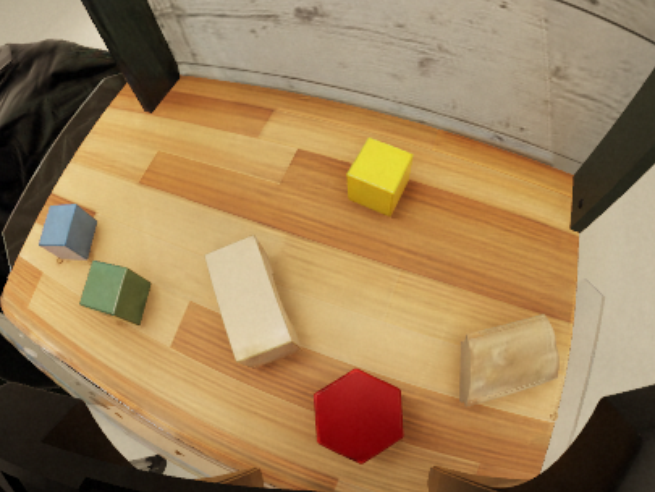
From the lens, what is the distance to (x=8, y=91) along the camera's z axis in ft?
1.154

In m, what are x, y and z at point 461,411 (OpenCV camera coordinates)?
(0.070, 0.088, 0.183)

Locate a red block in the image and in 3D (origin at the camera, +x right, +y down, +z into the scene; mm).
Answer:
(359,407), at (13, 68, 153)

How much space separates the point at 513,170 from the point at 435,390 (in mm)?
151

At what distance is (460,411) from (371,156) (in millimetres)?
149

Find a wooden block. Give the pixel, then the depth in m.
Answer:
[515, 368], 0.165 m

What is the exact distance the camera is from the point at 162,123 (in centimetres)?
27.6

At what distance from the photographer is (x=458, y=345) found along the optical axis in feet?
0.646

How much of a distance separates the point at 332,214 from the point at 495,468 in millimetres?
175

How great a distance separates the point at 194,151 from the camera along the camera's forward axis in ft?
0.858

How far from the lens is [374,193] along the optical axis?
211 mm

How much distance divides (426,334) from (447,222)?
0.069 m

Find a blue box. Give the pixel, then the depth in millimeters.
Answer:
(63,230), 214 millimeters

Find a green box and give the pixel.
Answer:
[99, 293]

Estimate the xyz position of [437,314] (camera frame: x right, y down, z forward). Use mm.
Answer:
(60, 38, 205)

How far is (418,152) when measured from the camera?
0.245 meters

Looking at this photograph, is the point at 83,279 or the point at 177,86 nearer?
the point at 83,279

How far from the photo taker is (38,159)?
35.6 cm

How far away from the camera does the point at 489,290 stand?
20.7 centimetres

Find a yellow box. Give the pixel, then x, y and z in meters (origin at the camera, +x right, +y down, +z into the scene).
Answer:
(372, 188), at (0.025, -0.031, 0.207)

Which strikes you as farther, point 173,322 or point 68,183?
point 68,183

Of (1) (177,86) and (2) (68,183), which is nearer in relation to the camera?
(2) (68,183)
